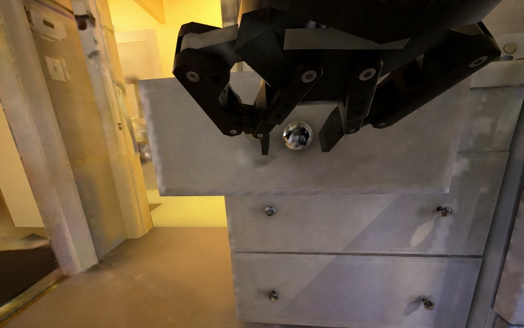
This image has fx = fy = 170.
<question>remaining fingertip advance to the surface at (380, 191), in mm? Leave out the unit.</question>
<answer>56</answer>
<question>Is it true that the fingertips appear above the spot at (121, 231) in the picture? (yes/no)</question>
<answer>Yes.</answer>
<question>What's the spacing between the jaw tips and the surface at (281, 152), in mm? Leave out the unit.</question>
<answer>36</answer>
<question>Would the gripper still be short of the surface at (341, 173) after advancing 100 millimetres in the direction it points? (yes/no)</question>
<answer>No.</answer>
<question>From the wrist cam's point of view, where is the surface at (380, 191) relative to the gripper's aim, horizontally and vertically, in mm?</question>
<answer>right 116, then down 36</answer>
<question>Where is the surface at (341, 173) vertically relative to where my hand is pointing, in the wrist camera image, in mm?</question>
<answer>down 17</answer>
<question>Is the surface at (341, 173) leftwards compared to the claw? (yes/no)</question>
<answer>No.</answer>
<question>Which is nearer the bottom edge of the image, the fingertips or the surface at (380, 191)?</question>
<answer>The surface at (380, 191).</answer>
